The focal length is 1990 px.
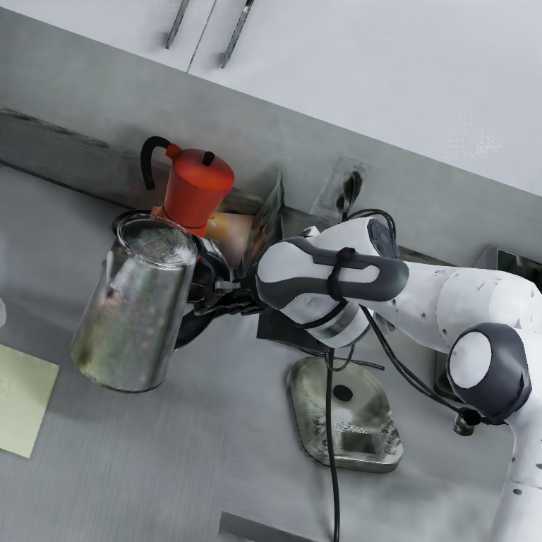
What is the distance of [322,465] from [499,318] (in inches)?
28.27

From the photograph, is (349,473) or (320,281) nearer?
(320,281)

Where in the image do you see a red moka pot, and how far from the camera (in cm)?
[184,205], 314.1 cm

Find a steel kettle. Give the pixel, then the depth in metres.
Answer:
(154, 257), 2.738 metres

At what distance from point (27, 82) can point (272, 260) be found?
800mm

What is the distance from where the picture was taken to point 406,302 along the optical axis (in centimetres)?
249.5

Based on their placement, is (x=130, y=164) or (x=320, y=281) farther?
(x=130, y=164)

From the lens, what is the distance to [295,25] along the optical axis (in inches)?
108.89

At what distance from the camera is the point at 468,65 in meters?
2.781

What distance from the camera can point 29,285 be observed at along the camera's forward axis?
312.8cm

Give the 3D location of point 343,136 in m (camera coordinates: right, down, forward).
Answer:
(0.119, -0.221, 3.271)

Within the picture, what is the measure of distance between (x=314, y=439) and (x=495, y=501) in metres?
0.316

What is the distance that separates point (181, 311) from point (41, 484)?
314 millimetres

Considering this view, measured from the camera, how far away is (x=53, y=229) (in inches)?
128.24

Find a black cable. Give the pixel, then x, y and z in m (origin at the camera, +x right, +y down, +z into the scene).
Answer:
(331, 445), at (0.091, 0.265, 3.017)

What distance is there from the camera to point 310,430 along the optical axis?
3063mm

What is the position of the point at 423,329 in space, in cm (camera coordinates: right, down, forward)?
(19.1, 7.3, 249.0)

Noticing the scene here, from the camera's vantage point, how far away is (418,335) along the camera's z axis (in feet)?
8.230

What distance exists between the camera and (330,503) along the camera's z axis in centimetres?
299.1
